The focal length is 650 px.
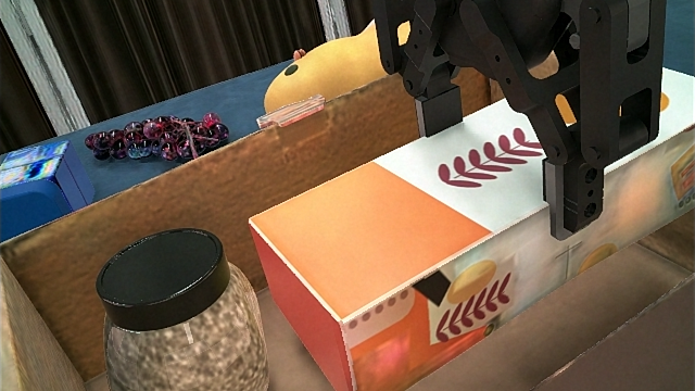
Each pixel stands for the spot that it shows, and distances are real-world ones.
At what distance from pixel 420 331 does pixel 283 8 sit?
100.0 centimetres

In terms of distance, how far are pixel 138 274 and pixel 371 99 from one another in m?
0.20

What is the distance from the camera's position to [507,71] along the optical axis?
231mm

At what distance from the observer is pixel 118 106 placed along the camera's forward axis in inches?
42.93

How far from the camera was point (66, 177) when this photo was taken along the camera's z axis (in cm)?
57.0

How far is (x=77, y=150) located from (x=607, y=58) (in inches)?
25.80

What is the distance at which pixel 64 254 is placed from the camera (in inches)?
14.84

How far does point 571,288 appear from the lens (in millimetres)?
392

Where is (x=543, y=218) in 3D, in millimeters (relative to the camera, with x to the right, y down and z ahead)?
(77, 9, 254)

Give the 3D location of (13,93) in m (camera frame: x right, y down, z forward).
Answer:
(-0.526, -0.160, 1.017)

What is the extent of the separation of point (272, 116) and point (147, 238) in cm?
11.7

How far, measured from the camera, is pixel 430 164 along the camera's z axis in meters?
0.29

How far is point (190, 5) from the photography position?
107.8 cm

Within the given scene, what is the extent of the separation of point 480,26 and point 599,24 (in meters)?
0.05

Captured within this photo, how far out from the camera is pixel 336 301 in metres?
0.23

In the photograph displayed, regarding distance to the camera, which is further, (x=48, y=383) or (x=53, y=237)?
(x=53, y=237)

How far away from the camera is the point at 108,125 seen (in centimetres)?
77.1

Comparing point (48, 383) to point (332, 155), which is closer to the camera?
point (48, 383)

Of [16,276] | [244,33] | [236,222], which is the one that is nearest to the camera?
[16,276]

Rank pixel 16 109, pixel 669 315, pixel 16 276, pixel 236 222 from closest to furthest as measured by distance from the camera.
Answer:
pixel 669 315 → pixel 16 276 → pixel 236 222 → pixel 16 109

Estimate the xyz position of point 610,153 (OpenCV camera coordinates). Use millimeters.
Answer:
(87, -14, 212)

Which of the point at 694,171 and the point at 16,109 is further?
the point at 16,109

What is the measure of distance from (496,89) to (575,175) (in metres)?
0.26
